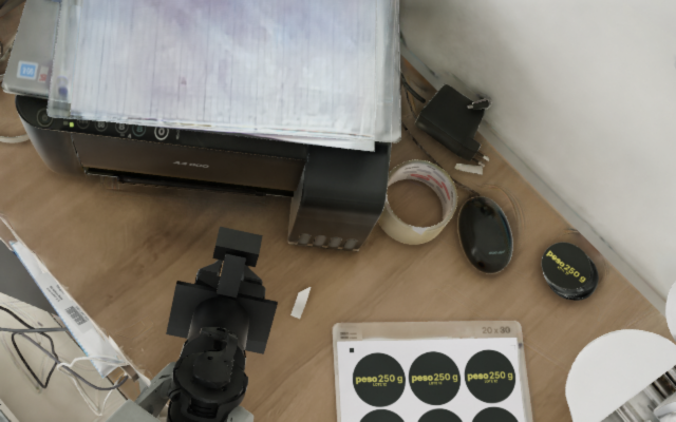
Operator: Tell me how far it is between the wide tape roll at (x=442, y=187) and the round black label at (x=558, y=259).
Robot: Estimated: 0.164 meters.
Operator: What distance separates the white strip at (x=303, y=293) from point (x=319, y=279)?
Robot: It's about 0.028 meters.
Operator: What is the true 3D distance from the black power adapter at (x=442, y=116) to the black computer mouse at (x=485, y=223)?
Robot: Best guess: 0.144 meters.
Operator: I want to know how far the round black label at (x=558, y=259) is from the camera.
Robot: The depth is 1.114 meters.
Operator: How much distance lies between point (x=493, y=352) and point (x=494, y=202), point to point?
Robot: Roughly 0.184 meters in a straight line.
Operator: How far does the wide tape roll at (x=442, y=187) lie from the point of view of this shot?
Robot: The camera is 1.115 meters from the wide tape roll at (x=442, y=187).
